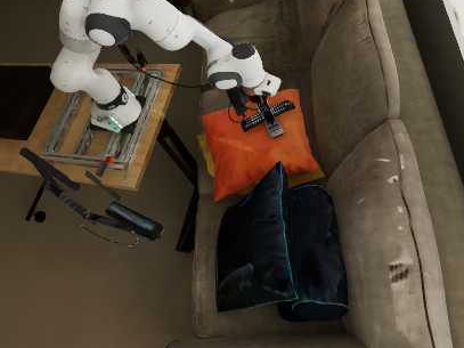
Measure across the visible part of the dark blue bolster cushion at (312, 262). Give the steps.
Real span ≈ 40.6 cm
Edge pixels: (312, 185), (312, 320)
Span in the image = 320 - 185 = 135 px
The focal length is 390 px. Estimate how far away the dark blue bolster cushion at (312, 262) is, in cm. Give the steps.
Depth = focal length * real span / span in the image = 390 * 40.6 / 135 = 117.3 cm
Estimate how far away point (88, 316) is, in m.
2.11
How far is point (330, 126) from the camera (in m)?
1.43
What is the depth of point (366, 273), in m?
1.06
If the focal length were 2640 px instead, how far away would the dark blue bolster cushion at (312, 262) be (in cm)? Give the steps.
Depth = focal length * real span / span in the image = 2640 * 40.6 / 135 = 794.0 cm
